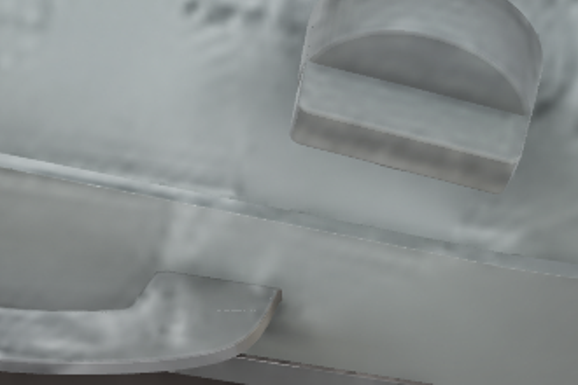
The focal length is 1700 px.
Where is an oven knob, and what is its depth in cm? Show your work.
Position in the image: (412, 60)
Edges: (304, 42), (535, 99)
Size in pixels = √((535 − 304)² + (99 − 42)²) = 238 px
True size ≈ 4.0 cm
Depth = focal length × true size / size in pixels = 1700 × 4.0 / 238 = 28.6 cm
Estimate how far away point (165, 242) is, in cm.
36.4
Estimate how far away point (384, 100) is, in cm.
28.5
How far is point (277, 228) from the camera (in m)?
0.35
